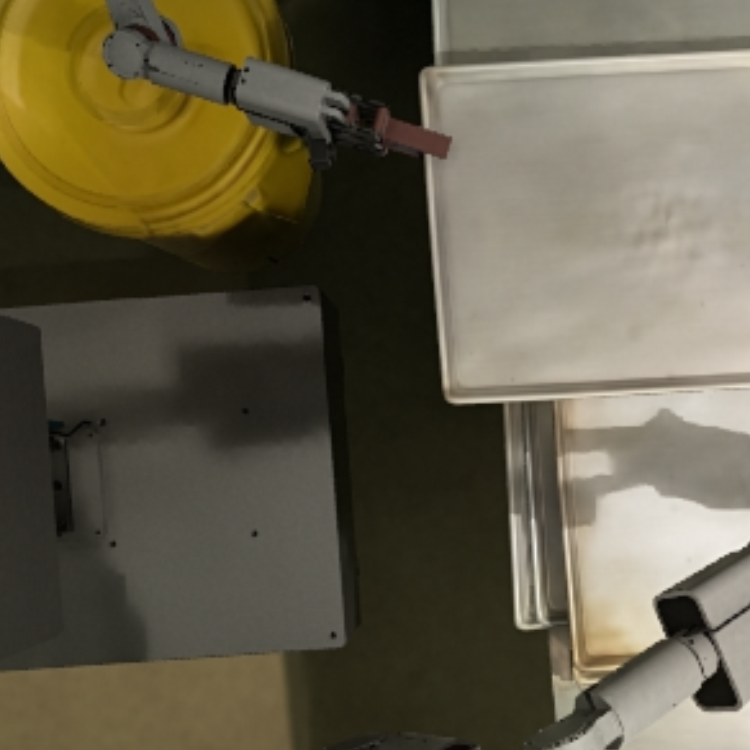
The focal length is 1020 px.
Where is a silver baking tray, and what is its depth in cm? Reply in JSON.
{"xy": [684, 214], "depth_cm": 100.3}
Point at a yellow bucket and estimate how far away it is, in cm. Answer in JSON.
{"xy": [232, 242], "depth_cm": 164.4}
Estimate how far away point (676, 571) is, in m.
1.04
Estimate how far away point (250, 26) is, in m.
1.35
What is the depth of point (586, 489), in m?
1.04
